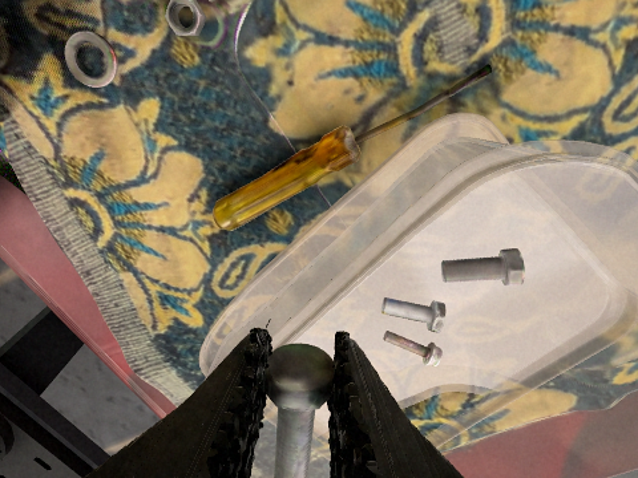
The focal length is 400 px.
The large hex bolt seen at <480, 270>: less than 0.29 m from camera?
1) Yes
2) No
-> 1
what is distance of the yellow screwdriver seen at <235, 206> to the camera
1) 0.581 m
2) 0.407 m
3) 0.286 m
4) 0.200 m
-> 4
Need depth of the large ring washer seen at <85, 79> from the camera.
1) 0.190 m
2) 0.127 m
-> 1
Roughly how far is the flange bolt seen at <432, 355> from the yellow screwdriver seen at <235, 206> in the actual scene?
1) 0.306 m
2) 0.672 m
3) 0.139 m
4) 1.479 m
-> 3
